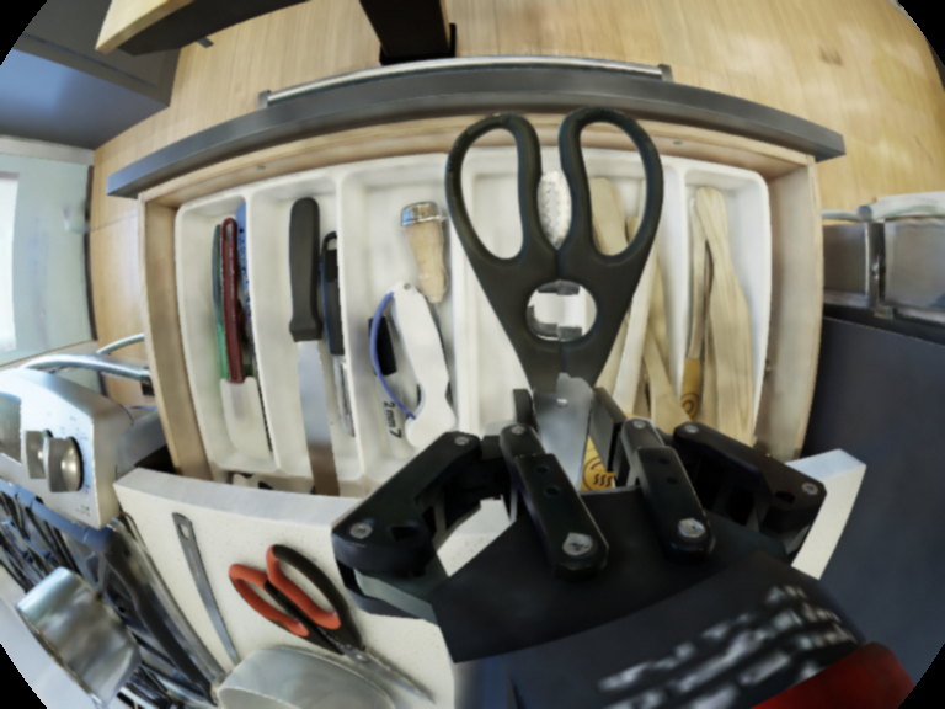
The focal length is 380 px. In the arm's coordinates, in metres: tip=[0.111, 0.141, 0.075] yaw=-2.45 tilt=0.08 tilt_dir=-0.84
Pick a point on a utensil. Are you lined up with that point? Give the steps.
Utensil: pixel (247, 410)
Where the gripper would land: (523, 339)
Error right in the image ~ -0.274 m
Error up in the image ~ -0.060 m
Image right, in the arm's axes = (cos(yaw), sin(yaw)) = (cos(-2.45), sin(-2.45)) = (-0.770, -0.638)
Image up, in the arm's axes = (-sin(yaw), cos(yaw)) = (0.638, -0.770)
Move = error right * image right + error up * image up = -0.274 * (-0.770, -0.638) + (-0.060) * (0.638, -0.770) = (0.173, 0.221) m
Target = tip + move = (0.111, 0.141) + (0.173, 0.221) = (0.284, 0.362) m
Length of the move = sqrt(0.173**2 + 0.221**2) = 0.281 m
Lined up (within 0.02 m)? 0.281 >= 0.02, so no
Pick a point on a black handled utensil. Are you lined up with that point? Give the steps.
Black handled utensil: pixel (308, 246)
Where the gripper would land: (523, 339)
Error right in the image ~ -0.188 m
Error up in the image ~ 0.092 m
Image right, in the arm's axes = (cos(yaw), sin(yaw)) = (cos(-2.45), sin(-2.45)) = (-0.770, -0.638)
Image up, in the arm's axes = (-sin(yaw), cos(yaw)) = (0.638, -0.770)
Move = error right * image right + error up * image up = -0.188 * (-0.770, -0.638) + 0.092 * (0.638, -0.770) = (0.203, 0.049) m
Target = tip + move = (0.111, 0.141) + (0.203, 0.049) = (0.314, 0.190) m
Length of the move = sqrt(0.203**2 + 0.049**2) = 0.209 m
Lined up (within 0.02 m)? 0.209 >= 0.02, so no
